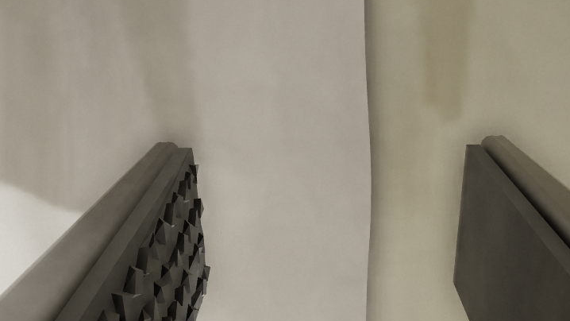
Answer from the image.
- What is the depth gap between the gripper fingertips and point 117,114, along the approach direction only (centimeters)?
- For the fingertips to be even with point 117,114, the arm must advance 1.6 cm.
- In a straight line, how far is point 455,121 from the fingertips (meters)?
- The distance from the fingertips to point 455,121 is 0.032 m.
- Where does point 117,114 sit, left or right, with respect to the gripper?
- Point 117,114 lies to the gripper's left.
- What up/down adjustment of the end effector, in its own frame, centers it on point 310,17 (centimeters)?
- For the arm to point straight at point 310,17, its up/down shift in the tool frame is 2.9 cm up.
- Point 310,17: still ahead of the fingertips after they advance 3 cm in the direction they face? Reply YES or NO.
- NO
